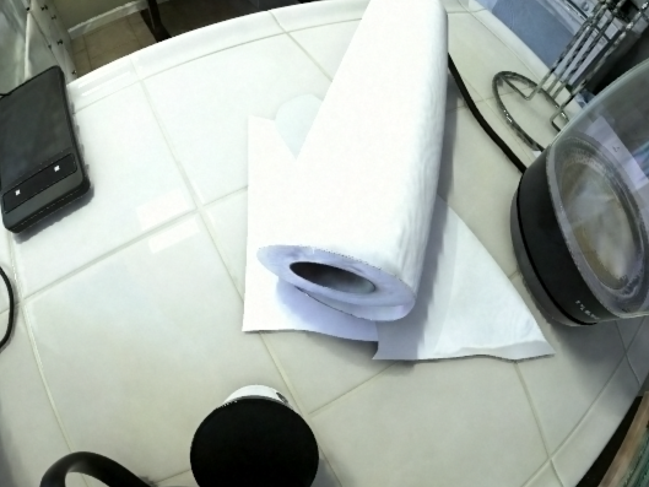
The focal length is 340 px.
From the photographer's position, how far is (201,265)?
20.6cm

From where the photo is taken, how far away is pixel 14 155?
18.9 cm

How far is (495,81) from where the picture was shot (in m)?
0.326

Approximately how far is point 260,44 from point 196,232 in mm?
204

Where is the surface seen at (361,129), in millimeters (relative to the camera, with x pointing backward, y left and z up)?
(-168, -20, 58)

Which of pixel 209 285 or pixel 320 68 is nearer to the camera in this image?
pixel 209 285

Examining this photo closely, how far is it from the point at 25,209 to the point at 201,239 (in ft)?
0.471

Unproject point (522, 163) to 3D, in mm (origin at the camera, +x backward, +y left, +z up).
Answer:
(-284, -191, 77)

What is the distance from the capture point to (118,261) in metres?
0.196

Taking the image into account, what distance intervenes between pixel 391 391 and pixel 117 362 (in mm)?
176

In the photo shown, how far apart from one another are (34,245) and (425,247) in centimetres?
26.3

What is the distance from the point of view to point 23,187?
183mm

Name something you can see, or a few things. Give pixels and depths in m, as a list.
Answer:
- white paper towel roll (363, 206): 0.148 m
- metal wire stand (507, 72): 0.341 m

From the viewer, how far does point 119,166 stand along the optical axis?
0.220 metres

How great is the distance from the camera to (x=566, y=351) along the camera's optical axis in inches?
9.26

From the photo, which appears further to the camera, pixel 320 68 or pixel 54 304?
pixel 320 68

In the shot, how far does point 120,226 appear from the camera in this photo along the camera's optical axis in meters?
0.204

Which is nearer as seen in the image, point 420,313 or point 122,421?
point 122,421
